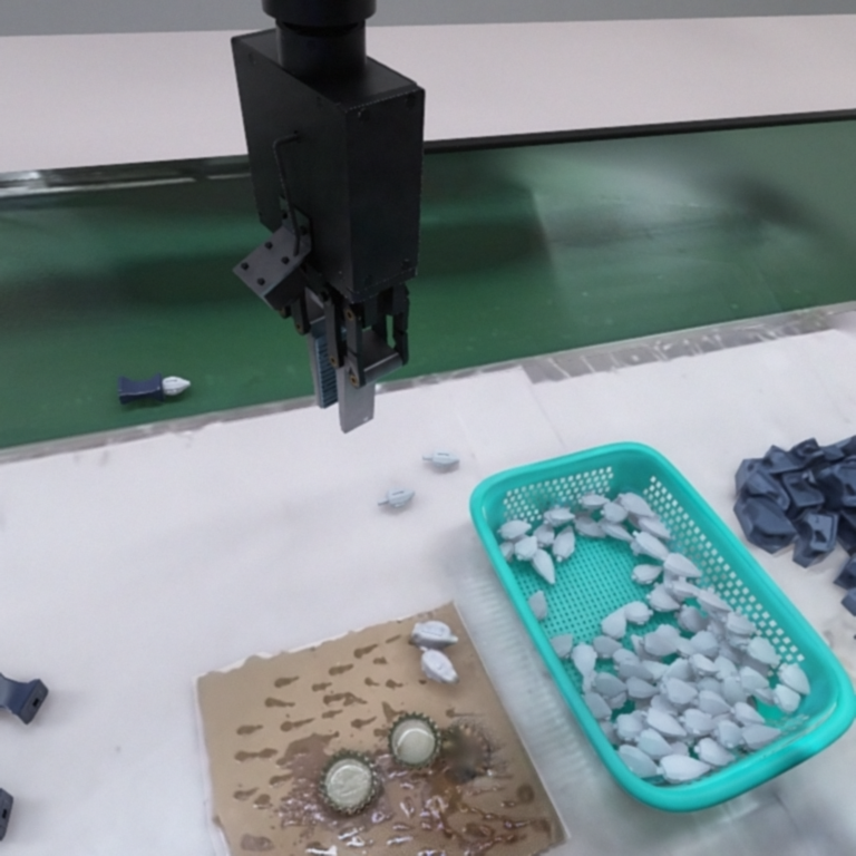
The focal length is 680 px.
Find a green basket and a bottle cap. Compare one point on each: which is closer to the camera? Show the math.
Green basket: pixel (634, 473), depth ≈ 49.3 cm
Bottle cap: pixel (353, 772), depth ≈ 37.0 cm
Compare the depths: 37.0 < 49.3
Answer: bottle cap
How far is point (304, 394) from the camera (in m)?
0.58
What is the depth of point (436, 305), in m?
0.68
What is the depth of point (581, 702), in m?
0.36
